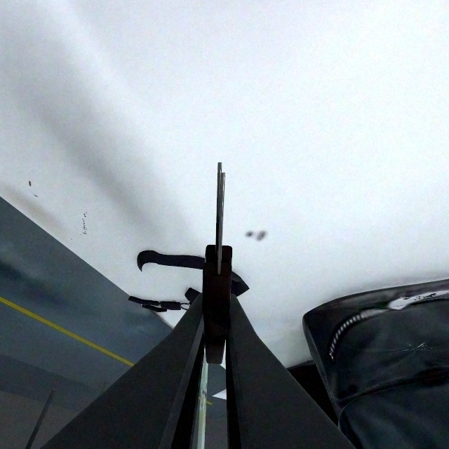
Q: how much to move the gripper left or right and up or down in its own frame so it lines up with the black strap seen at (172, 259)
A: 48 mm left, 55 mm down
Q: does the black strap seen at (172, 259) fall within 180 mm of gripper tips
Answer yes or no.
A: yes
